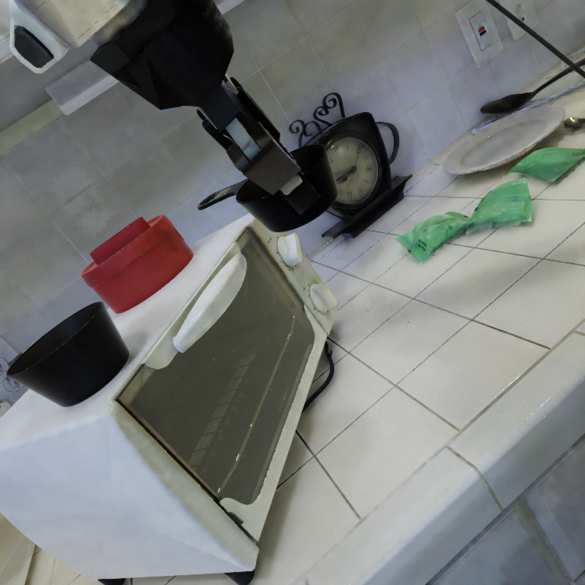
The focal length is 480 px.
**Give me the range from the camera to the white toaster oven seen at (x=181, y=447). [cm] A rough figure will do. Say it as you would aloud.**
Thirty-seven centimetres.

**Tell me how far into the scene the green packet seen at (x=507, y=201) sits, measured from the camera. [cm] A rough figure will do. Say it as you would aloud.**
Sixty-three centimetres.

**If I'm looking through this camera, how far away is the black clock seen at (x=340, y=140)? [cm] A rough figure will do. Say it as you would aloud.**
Eighty-seven centimetres.

**Distance of the red round container seen at (x=129, y=278) from the lens? [cm] A rough figure will do. Say it as you would aloud.**
Fifty-two centimetres.

**What's the additional depth of the white plate seen at (x=524, y=127) compared with the black measuring cup seen at (x=62, y=350)? [cm] A rough figure will do. Say it as you would aloud.**
Fifty-one centimetres.

**i need the depth for the surface at (x=120, y=87)
[cm] A rough figure will do. Say it as you would aloud.**
Seventy-nine centimetres.

**Need to know the nearer one: the surface at (x=558, y=369) or the surface at (x=12, y=158).**
The surface at (x=558, y=369).

